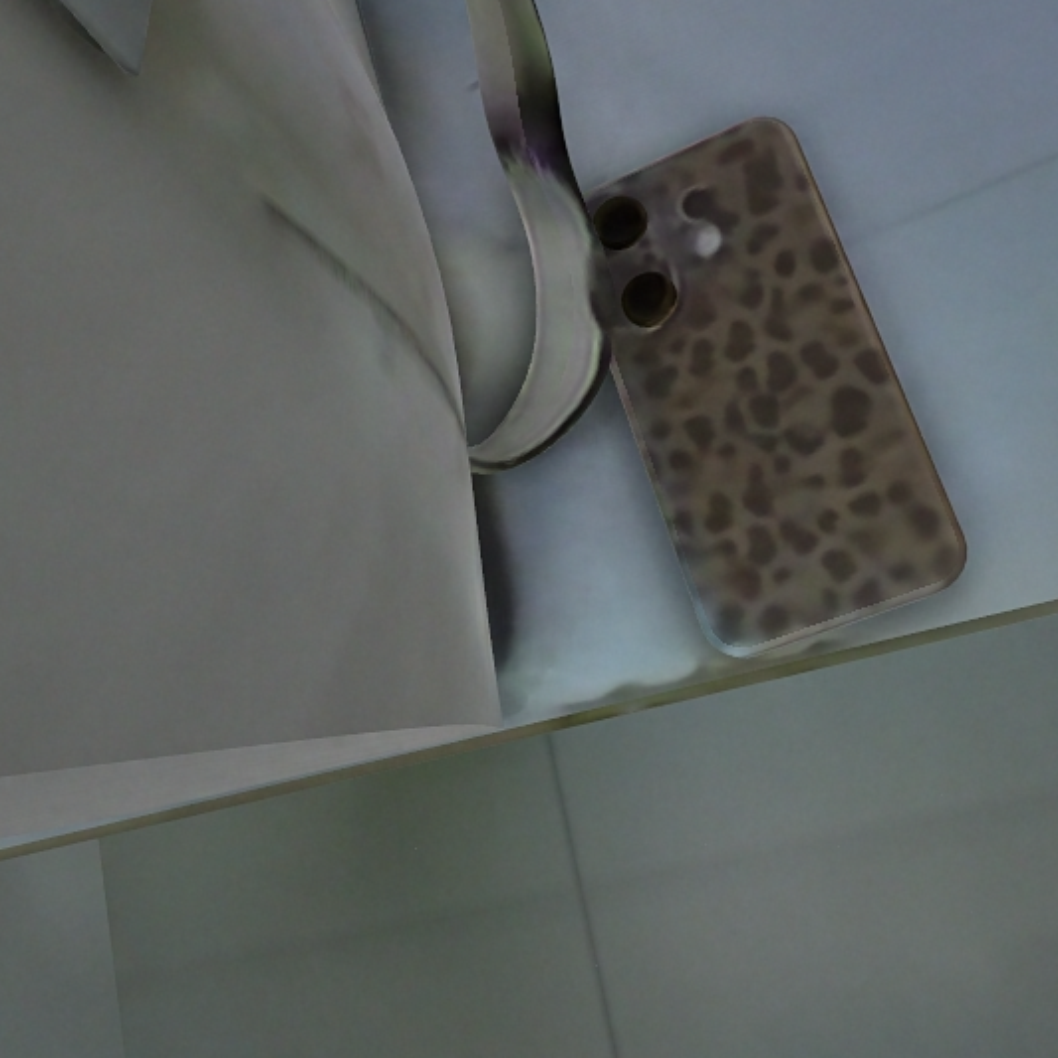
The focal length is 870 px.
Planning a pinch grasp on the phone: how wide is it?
74 mm
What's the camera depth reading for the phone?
250 mm
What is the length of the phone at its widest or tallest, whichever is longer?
150 mm
